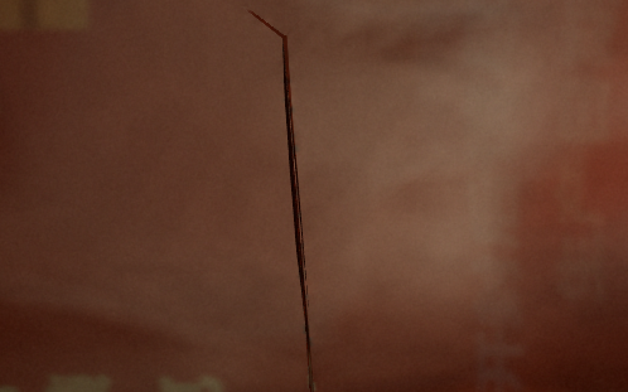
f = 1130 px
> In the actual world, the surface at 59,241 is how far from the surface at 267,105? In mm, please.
22
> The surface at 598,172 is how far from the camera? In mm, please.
95
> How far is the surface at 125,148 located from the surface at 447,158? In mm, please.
26
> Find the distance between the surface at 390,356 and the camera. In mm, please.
104
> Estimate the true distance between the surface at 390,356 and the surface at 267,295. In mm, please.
13
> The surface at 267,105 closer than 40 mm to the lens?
No.
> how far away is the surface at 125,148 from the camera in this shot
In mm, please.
91
